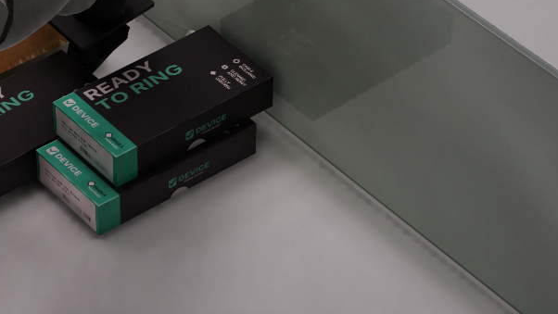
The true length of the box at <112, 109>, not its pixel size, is 20 centimetres.
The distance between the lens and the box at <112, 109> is 253 centimetres.
